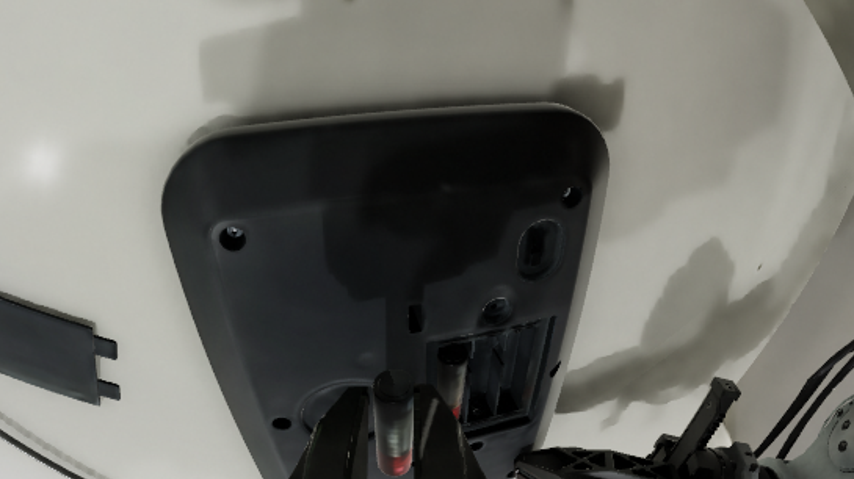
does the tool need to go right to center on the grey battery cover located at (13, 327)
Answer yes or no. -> no
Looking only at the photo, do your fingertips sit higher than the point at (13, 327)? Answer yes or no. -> no
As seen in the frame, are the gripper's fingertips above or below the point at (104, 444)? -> above
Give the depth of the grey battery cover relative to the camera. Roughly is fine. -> roughly 12 centimetres
